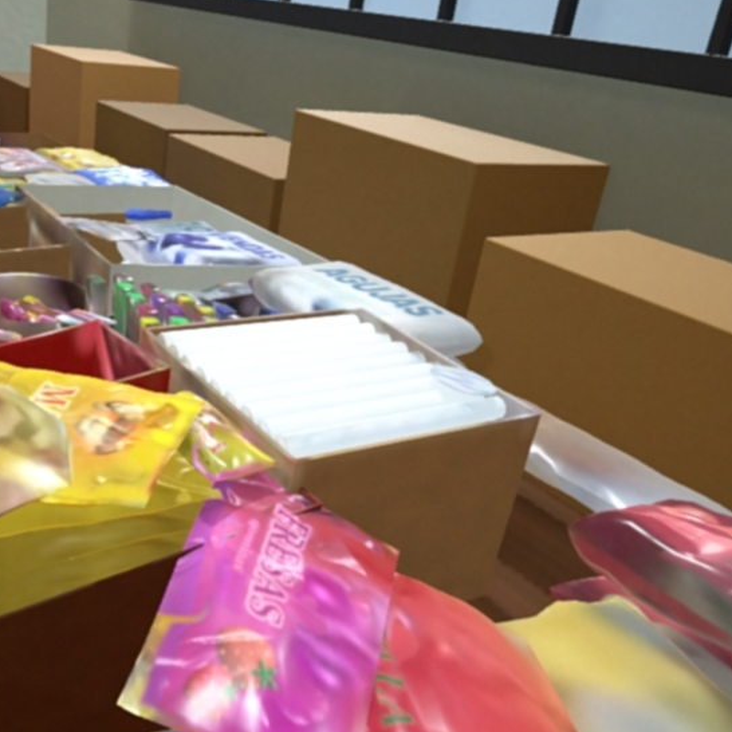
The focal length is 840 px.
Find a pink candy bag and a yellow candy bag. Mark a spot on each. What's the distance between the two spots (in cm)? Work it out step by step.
Pink candy bag: pixel (272, 629), depth ~ 31.8 cm
Yellow candy bag: pixel (118, 439), depth ~ 38.5 cm
Offset in the image plane ~ 9.5 cm
Depth offset = 38.5 - 31.8 = 6.7 cm
Distance = sqrt(offset in the image plane**2 + depth offset**2) = sqrt(9.5**2 + 6.7**2) = 11.6 cm
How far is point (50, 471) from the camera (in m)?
0.35
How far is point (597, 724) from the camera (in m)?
0.35
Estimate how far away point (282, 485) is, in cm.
40.7
